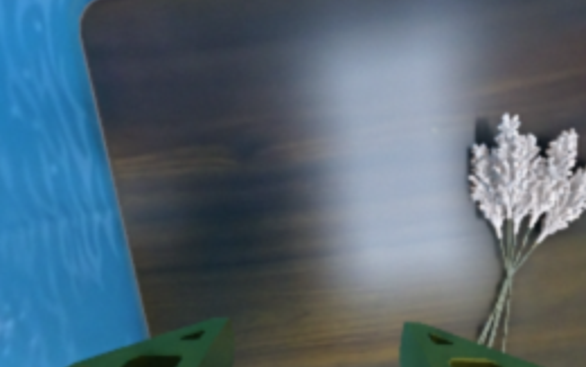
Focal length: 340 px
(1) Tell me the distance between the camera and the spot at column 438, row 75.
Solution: 301mm
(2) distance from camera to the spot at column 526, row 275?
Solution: 298mm
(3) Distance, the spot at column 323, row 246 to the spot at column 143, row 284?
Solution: 180mm
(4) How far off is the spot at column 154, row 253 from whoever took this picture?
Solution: 334mm
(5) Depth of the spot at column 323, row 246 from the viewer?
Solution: 317mm
